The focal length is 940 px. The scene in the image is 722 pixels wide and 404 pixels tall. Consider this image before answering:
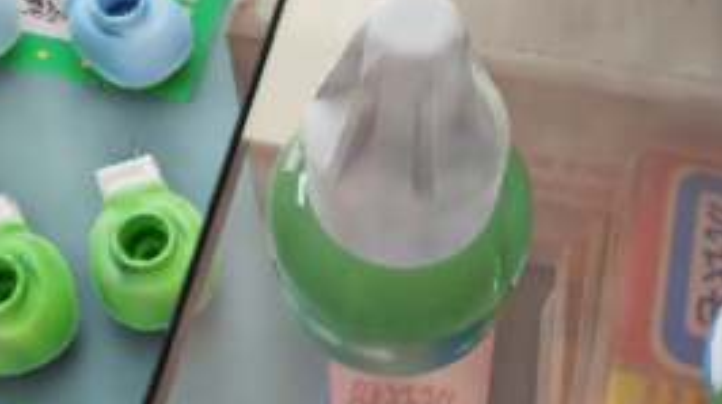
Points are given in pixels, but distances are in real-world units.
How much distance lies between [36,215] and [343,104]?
38.8cm

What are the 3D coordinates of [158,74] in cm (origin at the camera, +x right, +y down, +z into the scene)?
(-10.3, -6.5, 48.1)

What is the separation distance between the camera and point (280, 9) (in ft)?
0.62

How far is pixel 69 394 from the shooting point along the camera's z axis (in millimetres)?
434

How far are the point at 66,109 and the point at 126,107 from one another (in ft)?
0.10

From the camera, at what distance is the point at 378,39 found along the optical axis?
9.7cm

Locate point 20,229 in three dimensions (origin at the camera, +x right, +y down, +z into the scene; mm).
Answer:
(-154, 12, 437)

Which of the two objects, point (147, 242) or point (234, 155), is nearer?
point (234, 155)

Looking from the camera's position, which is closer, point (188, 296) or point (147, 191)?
point (188, 296)

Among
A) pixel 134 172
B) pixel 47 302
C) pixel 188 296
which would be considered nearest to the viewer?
pixel 188 296

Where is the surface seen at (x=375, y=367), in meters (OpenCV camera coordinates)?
(0.002, 0.026, 0.151)

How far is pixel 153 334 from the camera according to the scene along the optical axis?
0.44 meters

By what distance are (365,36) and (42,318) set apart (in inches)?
13.60

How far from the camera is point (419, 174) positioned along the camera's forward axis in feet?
0.35

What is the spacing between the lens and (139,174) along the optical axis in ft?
1.45

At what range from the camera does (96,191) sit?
18.64 inches

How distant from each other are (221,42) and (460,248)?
40.2 centimetres

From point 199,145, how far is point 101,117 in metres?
0.05

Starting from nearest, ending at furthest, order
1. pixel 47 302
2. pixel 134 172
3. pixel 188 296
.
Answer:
pixel 188 296 → pixel 47 302 → pixel 134 172

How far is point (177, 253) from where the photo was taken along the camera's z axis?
1.384 ft

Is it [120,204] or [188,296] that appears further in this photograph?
[120,204]

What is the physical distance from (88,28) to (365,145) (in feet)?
1.28

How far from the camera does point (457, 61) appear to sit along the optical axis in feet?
0.33
